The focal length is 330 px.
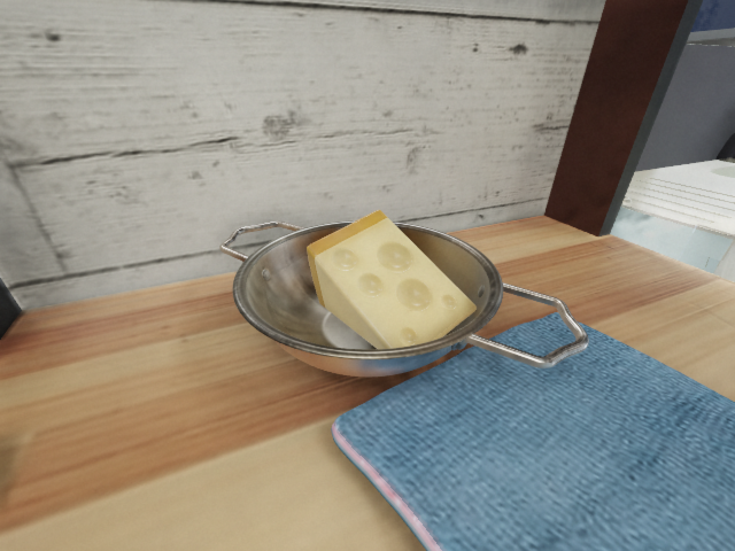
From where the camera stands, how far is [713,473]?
81 mm

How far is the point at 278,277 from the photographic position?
14.3cm

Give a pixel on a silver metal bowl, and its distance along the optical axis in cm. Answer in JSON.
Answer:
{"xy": [270, 292], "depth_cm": 13.6}

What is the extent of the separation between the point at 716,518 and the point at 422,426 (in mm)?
65

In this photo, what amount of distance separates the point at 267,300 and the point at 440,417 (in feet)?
0.252

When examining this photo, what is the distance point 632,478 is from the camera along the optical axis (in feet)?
0.263

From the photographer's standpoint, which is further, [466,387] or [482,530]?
[466,387]

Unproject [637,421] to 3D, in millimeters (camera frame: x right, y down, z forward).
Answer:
(76, 41, 93)

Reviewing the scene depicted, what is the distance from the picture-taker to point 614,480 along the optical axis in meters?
0.080

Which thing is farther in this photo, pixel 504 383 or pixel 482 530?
pixel 504 383

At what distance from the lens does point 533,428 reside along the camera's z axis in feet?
0.302

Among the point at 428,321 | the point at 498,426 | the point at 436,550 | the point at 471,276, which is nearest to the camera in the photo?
the point at 436,550

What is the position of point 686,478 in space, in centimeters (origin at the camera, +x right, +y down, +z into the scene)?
(7.7, 4.9, 8.0)

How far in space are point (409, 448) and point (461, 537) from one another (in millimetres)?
22

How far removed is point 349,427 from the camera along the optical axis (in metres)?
0.092

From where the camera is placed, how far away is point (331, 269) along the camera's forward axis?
12.1cm

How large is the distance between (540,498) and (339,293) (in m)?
0.080

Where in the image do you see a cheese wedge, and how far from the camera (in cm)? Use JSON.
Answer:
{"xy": [349, 280], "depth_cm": 11.9}

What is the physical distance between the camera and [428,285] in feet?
0.401
